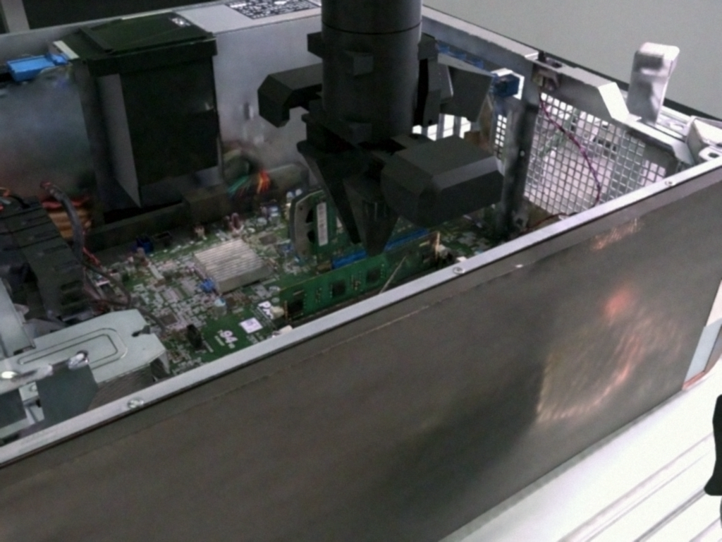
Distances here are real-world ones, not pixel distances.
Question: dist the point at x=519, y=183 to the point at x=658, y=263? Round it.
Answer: 22 centimeters.

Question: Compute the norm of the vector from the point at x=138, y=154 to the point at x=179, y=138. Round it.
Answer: 3 centimeters.

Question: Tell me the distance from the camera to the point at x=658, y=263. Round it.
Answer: 38 centimeters.

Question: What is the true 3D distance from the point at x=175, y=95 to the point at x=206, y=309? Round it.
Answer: 16 centimeters.

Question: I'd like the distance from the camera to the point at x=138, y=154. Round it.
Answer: 55 centimeters.

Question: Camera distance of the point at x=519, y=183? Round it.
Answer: 58 centimeters.

